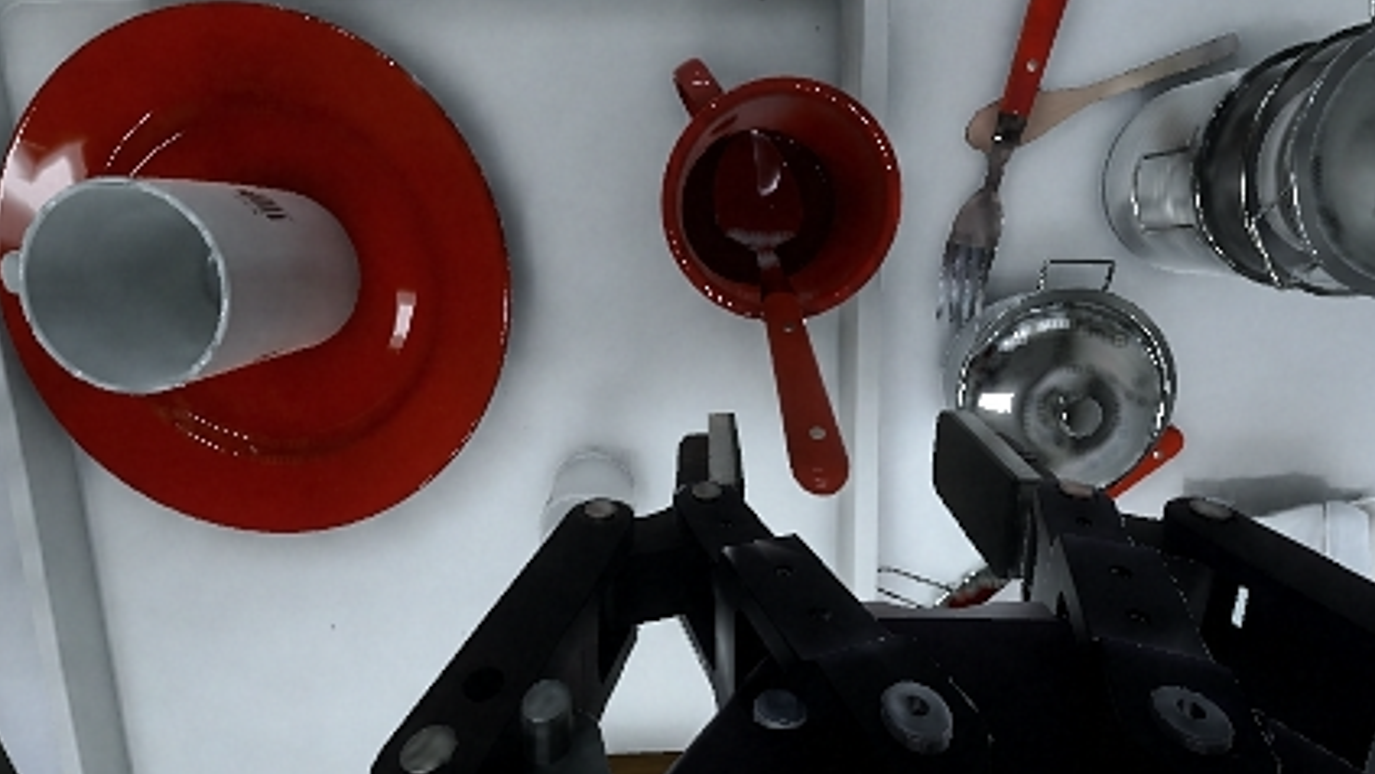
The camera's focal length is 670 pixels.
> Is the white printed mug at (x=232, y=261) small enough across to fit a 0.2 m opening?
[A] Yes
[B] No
A
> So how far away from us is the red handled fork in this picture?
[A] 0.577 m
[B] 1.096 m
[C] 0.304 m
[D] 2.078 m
C
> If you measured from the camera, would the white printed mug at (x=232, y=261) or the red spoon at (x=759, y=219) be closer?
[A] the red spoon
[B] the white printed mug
B
